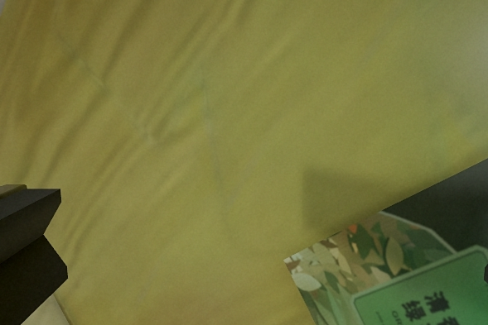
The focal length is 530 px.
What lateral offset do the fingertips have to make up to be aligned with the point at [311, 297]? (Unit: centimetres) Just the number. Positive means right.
1.3
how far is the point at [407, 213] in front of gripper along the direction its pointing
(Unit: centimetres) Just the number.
2.8
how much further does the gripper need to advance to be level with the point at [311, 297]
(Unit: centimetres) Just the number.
4.7
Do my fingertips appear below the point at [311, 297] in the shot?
no
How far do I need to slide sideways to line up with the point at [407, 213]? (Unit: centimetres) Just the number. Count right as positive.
4.0
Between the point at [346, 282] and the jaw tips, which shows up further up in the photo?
the jaw tips
